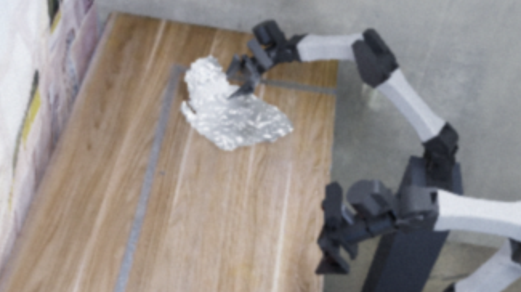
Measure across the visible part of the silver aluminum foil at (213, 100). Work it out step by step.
Physical size ≈ 27.7 cm
Edges: (186, 78), (263, 141)
Size in the image = √((263 − 186)² + (141 − 78)²) = 99 px
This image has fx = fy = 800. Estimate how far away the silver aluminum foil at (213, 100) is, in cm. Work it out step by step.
Distance = focal length × physical size / size in the image = 800 × 27.7 / 99 = 223.8 cm
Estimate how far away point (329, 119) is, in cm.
230.4
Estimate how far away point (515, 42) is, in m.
2.450
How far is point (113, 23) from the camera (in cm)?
249.7
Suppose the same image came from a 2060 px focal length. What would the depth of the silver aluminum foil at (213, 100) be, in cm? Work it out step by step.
Distance = focal length × physical size / size in the image = 2060 × 27.7 / 99 = 576.4 cm
